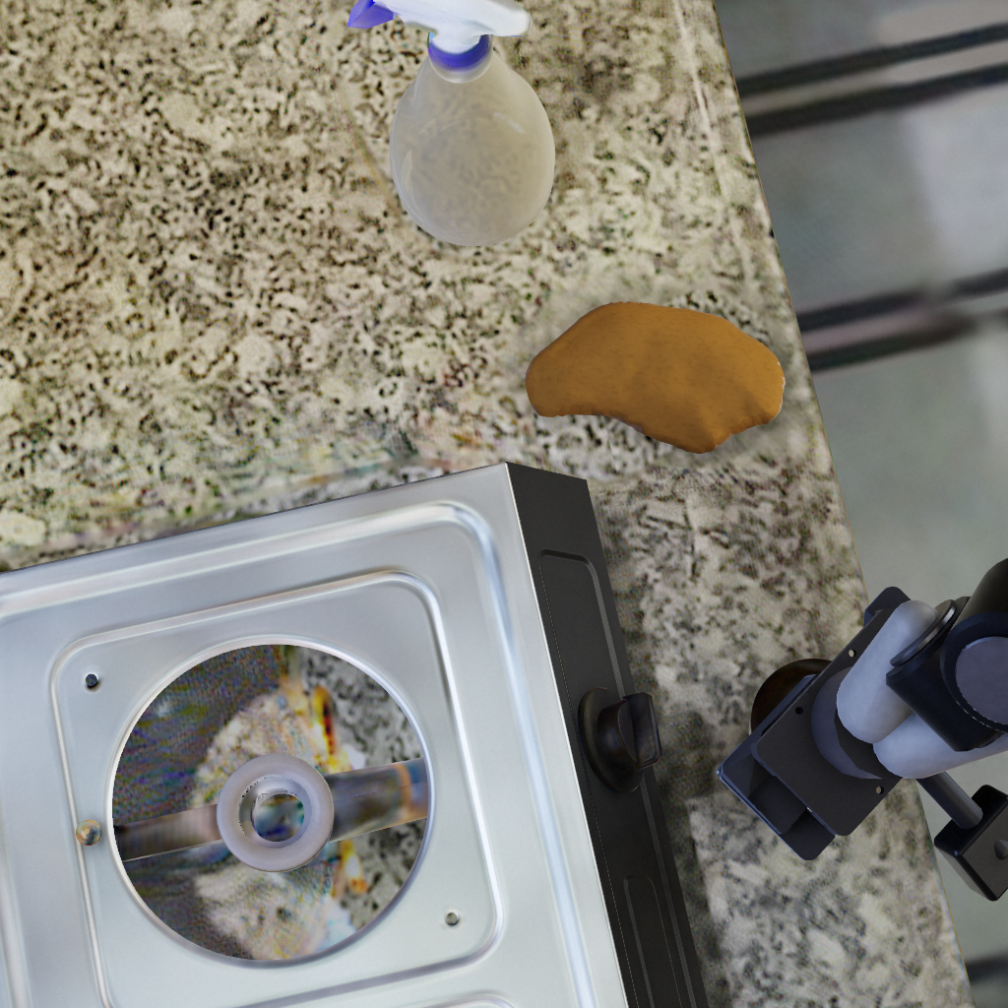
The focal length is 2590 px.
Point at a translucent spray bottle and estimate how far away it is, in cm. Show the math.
Location: (461, 175)
Opposite edges: (389, 156), (554, 142)
Size in the image = √((554 − 389)² + (156 − 142)²) = 166 px
Real size ≈ 9.3 cm
Depth = focal length × real size ÷ size in the image = 2590 × 9.3 ÷ 166 = 145.1 cm
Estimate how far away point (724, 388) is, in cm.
145.2
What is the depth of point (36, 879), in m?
1.289
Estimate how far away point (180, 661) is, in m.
1.318
